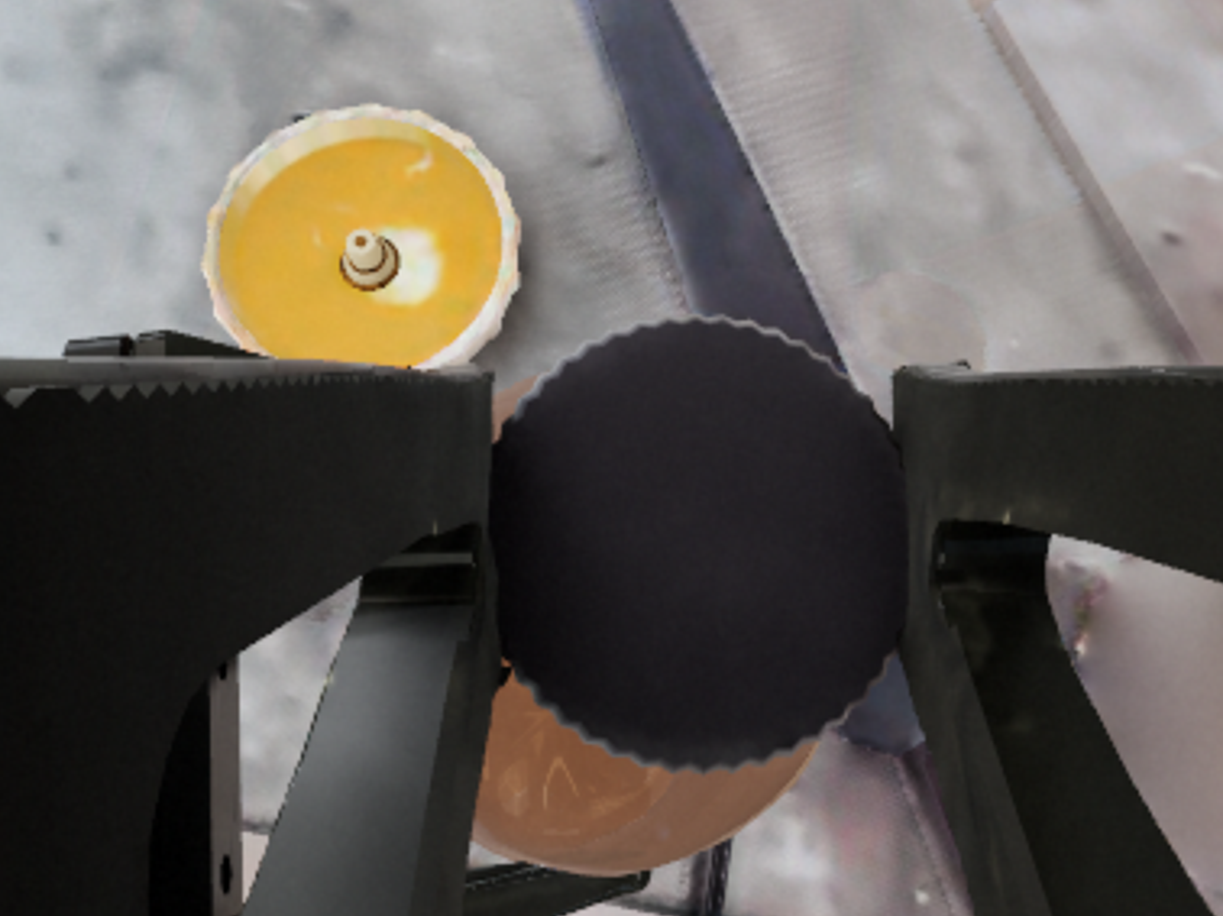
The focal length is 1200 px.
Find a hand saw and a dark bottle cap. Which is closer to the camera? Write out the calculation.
Hand saw: at (648, 66), depth ≈ 42.9 cm
Dark bottle cap: at (732, 509), depth ≈ 7.8 cm
Compare the depths: 7.8 < 42.9
Answer: dark bottle cap
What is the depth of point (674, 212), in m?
0.408
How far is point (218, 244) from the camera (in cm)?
38.5
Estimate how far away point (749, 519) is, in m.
0.078
